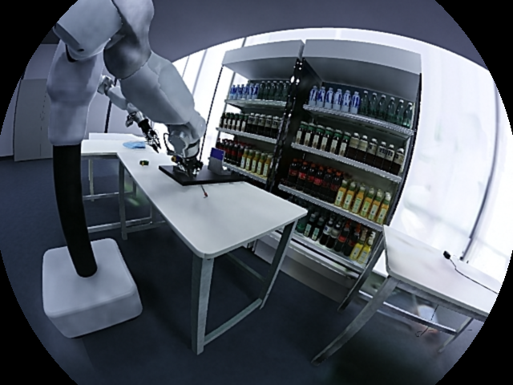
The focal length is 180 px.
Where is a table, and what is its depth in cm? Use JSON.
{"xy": [421, 260], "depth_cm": 51.9}
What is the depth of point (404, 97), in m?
1.03
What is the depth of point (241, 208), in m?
0.66
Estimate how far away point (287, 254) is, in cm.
135.0
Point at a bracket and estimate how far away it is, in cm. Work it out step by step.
Pixel: (216, 153)
Edges: (219, 149), (219, 174)
Span in pixels = 174 - 149 = 25 px
Physical span ≈ 14.0 cm
Distance = focal length · physical span / span in pixels = 180 · 14.0 / 25 = 100.8 cm
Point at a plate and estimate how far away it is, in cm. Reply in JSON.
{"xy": [211, 178], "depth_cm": 86.2}
